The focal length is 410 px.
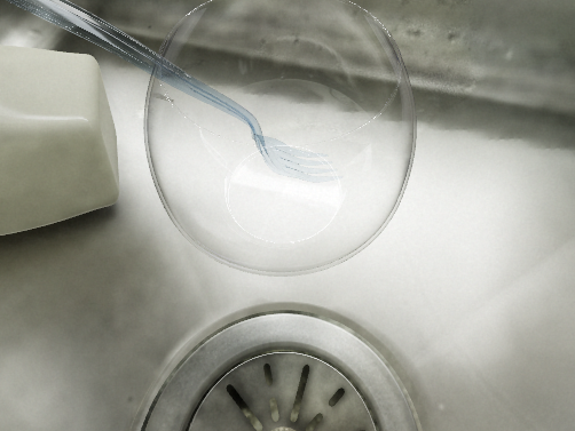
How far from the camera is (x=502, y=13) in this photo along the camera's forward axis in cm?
24.8

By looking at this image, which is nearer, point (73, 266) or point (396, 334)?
point (396, 334)

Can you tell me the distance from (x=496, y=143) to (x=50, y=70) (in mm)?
248

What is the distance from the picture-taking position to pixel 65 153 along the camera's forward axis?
18.0 centimetres

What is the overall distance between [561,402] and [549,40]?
0.22 m

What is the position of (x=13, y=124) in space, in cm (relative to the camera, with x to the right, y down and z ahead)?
(-10.9, -3.7, 16.5)

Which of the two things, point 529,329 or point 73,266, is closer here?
point 529,329

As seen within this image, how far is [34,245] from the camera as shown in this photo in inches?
8.58

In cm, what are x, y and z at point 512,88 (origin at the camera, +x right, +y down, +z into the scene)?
(15.5, -8.8, 26.5)

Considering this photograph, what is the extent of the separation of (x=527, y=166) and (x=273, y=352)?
182 mm

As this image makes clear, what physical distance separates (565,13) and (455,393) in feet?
0.78

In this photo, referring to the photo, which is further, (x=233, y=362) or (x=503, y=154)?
(x=503, y=154)

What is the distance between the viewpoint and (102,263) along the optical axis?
0.21 meters

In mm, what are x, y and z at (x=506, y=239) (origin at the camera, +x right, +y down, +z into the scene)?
(117, 12, 214)

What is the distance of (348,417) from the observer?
18.7cm

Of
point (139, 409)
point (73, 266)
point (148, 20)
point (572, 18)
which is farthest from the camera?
point (148, 20)

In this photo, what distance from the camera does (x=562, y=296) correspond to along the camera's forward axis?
19.8 centimetres

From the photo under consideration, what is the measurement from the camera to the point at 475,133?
0.25 metres

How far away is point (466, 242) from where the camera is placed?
0.21 meters

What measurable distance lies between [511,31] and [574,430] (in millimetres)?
231

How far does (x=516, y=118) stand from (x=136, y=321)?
0.25m

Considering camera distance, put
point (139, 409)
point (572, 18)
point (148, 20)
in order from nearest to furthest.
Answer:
1. point (139, 409)
2. point (572, 18)
3. point (148, 20)

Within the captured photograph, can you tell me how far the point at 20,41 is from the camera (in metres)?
0.29
